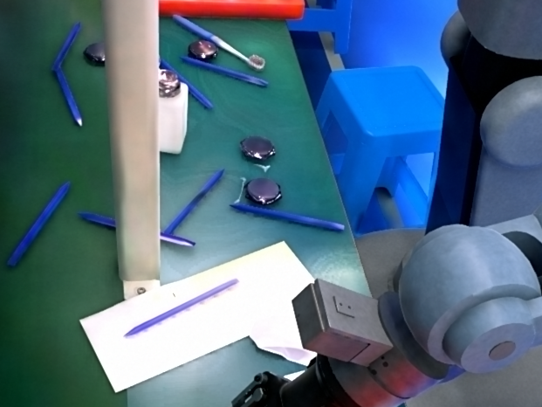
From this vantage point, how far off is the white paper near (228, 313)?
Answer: 849mm
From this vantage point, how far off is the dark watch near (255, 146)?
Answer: 1055mm
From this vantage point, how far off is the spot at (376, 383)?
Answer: 512mm
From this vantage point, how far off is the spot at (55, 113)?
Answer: 1075mm
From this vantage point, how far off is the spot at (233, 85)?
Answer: 1178mm
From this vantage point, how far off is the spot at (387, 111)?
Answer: 1711mm
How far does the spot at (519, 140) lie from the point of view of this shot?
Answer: 1040mm
